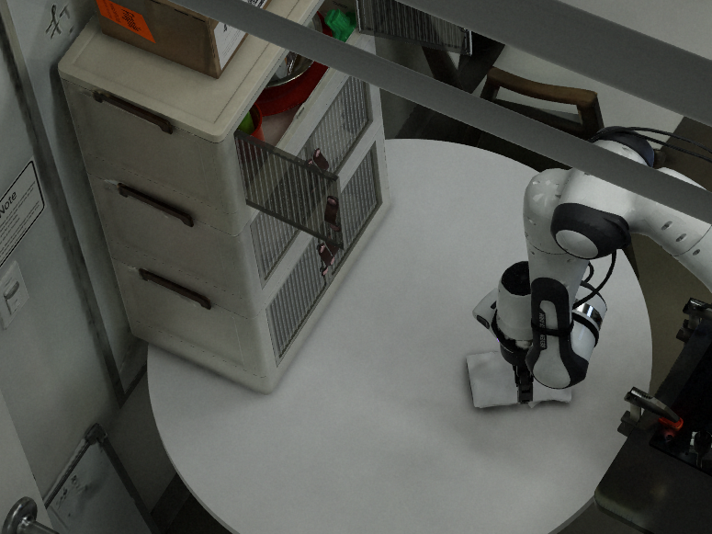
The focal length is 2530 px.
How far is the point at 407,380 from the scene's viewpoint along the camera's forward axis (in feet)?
14.911

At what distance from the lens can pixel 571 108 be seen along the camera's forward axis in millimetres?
5269

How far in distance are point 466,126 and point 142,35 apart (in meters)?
1.916

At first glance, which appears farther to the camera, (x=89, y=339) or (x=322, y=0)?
(x=89, y=339)

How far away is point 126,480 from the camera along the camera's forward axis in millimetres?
4837

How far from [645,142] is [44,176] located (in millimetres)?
988

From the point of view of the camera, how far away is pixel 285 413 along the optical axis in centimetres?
452.6

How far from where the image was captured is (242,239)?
4.114 metres

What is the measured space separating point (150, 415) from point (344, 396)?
0.560 meters

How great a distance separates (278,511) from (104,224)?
0.591 meters

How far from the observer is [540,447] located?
445.8 cm

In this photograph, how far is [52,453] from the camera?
4588 mm

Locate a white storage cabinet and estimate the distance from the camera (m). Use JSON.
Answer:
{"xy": [210, 231], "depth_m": 4.121}

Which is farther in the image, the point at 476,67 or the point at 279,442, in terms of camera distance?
the point at 476,67

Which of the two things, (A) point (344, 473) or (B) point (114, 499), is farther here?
(B) point (114, 499)

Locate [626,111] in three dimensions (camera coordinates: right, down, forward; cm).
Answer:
(55.9, -32.1, 524.0)

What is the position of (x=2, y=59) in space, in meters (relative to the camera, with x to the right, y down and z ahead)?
(-0.536, -0.314, 3.829)

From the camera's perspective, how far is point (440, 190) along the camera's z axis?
187.18 inches
